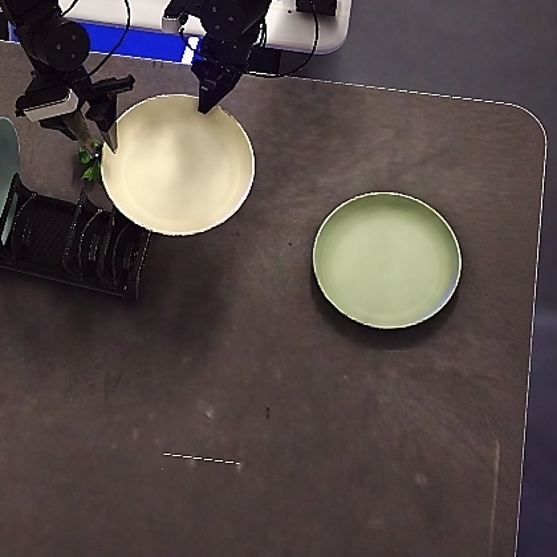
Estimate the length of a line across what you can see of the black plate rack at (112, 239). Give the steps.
True size: about 19.9 cm
Edges: (1, 217), (147, 255)
Size in pixels = sqrt((147 - 1)^2 + (255 - 217)^2) = 151 px
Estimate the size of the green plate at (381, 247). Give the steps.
True size: about 19.5 cm
Edges: (312, 260), (461, 260)
Size in pixels = 461 - 312 = 149 px
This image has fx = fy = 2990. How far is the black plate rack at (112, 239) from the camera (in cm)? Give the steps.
Depth = focal length * true size / size in pixels = 2990 * 19.9 / 151 = 394.0 cm
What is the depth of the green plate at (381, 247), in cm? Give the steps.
Depth = focal length * true size / size in pixels = 2990 * 19.5 / 149 = 391.3 cm
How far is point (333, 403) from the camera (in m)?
3.874
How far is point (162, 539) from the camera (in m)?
3.790
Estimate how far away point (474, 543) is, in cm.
379.3
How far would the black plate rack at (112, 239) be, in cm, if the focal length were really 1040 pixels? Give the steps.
Depth = focal length * true size / size in pixels = 1040 * 19.9 / 151 = 137.1 cm
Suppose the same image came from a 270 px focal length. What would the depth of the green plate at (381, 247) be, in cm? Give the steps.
Depth = focal length * true size / size in pixels = 270 * 19.5 / 149 = 35.3 cm
